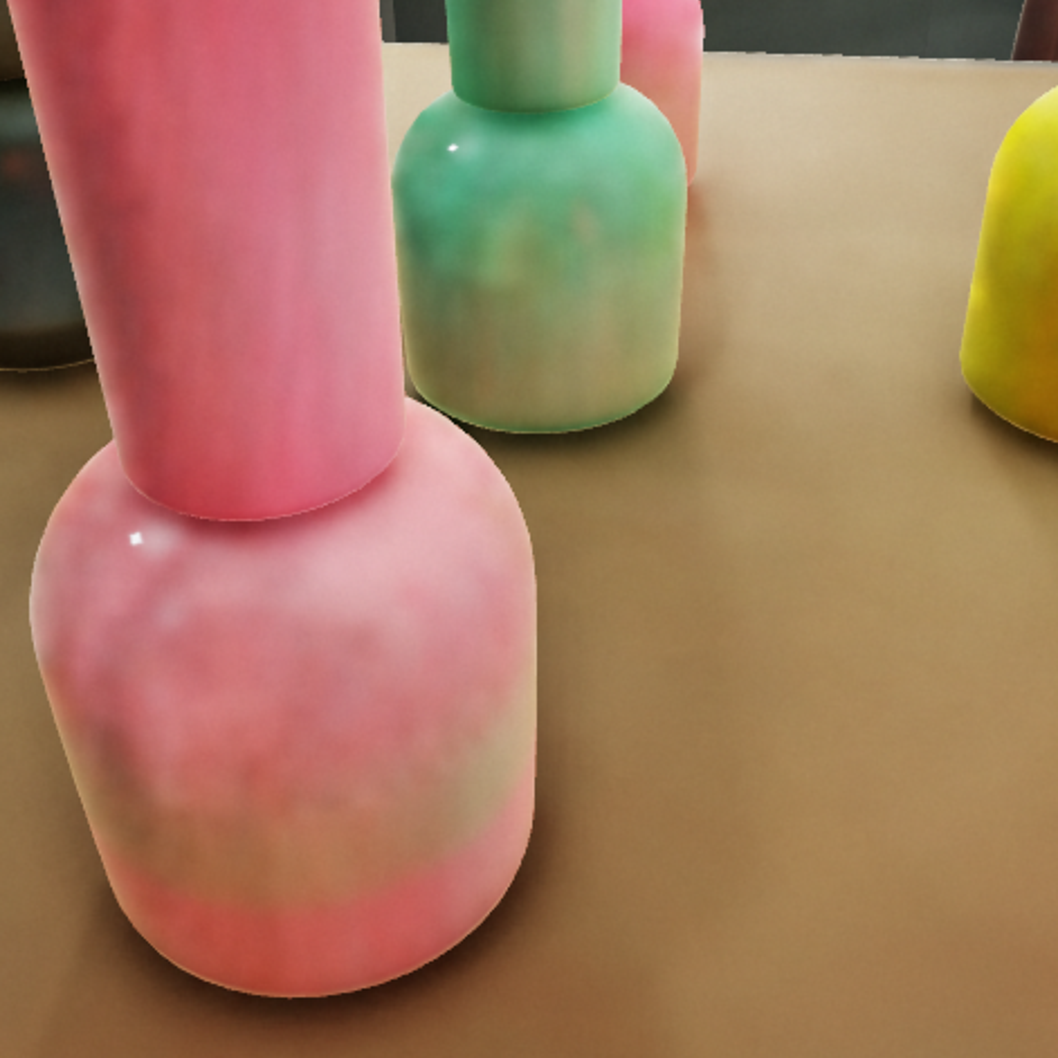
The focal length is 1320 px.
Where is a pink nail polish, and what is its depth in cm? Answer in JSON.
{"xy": [389, 625], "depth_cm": 6.9}
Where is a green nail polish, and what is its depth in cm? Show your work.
Pixel: (533, 221)
Endpoints: (535, 114), (552, 433)
Apparent span = sqrt((552 - 535)**2 + (433 - 114)**2) = 319 px
Actual span ~ 3.2 cm
Depth = focal length * actual span / apparent span = 1320 * 3.2 / 319 = 13.2 cm
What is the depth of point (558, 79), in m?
0.12
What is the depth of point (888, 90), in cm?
22.6
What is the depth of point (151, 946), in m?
0.09
